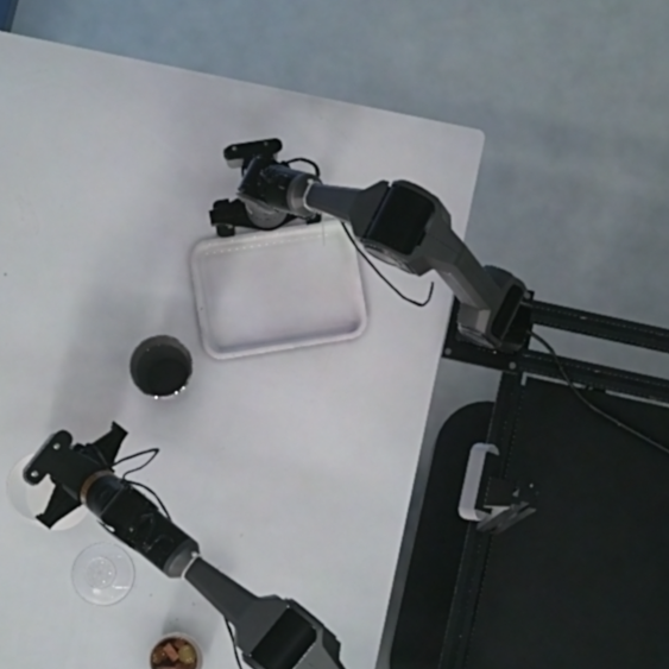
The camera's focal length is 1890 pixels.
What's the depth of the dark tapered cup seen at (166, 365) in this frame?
8.6 feet
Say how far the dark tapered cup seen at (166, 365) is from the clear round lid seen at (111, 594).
1.1 feet
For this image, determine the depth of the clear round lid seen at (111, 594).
8.1 feet
